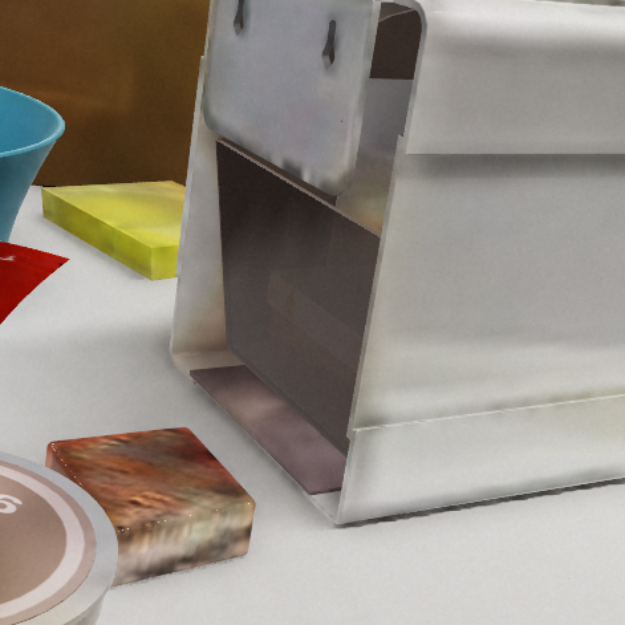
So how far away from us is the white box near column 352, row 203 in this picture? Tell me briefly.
In this image, the depth of the white box near column 352, row 203 is roughly 41.2cm.
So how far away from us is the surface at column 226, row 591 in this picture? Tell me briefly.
In this image, the depth of the surface at column 226, row 591 is roughly 28.3cm.
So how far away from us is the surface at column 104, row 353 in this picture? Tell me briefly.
In this image, the depth of the surface at column 104, row 353 is roughly 40.4cm.
